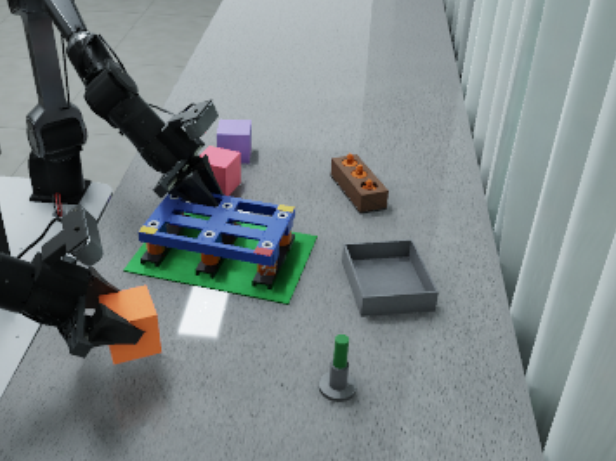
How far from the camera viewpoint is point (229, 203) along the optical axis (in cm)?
111.8

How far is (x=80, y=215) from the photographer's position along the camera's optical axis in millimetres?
791

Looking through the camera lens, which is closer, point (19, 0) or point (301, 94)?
point (19, 0)

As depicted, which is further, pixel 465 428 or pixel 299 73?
pixel 299 73

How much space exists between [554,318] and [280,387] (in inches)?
12.90

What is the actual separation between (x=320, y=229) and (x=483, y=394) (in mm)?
388

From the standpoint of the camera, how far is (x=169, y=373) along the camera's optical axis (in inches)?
35.80

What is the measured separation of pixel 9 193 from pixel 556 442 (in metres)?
1.08

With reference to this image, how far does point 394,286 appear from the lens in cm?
106.4

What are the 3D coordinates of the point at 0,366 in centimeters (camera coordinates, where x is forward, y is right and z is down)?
(103.7, -44.0, 19.5)

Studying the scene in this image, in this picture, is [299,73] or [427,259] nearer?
[427,259]

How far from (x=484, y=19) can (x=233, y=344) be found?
886mm

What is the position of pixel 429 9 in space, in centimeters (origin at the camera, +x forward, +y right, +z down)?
(209.9, 33.5, -61.6)

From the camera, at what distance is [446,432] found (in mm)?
857

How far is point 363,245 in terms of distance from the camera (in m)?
1.10

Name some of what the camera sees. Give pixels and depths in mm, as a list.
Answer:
- orange block (132, 298): 866 mm
- bin (393, 272): 1091 mm
- plate (236, 276): 1067 mm

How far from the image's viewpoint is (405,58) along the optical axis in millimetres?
1795

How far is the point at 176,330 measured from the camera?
97.4cm
